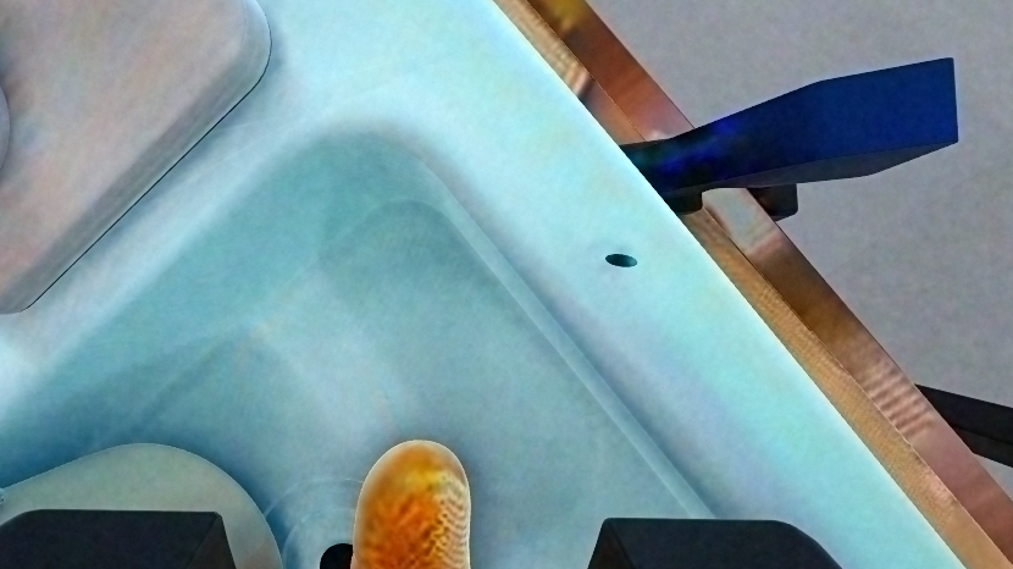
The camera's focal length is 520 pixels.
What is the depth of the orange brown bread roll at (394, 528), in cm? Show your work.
Physical size: about 3.0 cm
Edge pixels: (353, 528), (469, 528)
Size in pixels = 469 - 353 = 116 px
Distance = focal length * physical size / size in pixels = 520 * 3.0 / 116 = 13.4 cm
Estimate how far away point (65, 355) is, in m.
0.109
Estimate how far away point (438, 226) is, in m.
0.149
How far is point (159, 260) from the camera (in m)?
0.103
